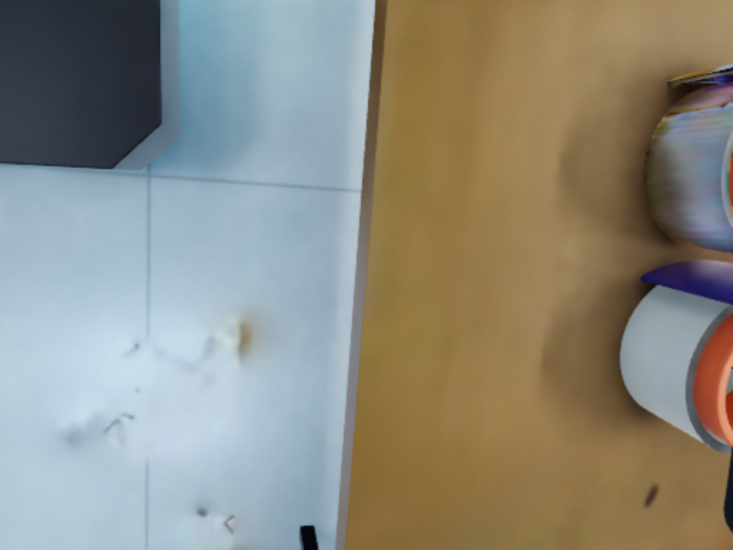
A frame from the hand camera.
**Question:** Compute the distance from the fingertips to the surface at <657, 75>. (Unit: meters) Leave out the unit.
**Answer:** 0.275

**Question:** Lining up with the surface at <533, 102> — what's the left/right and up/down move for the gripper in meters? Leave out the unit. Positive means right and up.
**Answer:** (0.081, 0.072)

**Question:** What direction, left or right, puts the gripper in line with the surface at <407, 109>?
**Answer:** right

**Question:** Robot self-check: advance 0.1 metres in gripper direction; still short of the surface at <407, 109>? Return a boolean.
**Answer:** True

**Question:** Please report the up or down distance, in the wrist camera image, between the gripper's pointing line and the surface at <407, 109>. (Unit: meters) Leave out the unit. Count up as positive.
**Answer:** 0.067

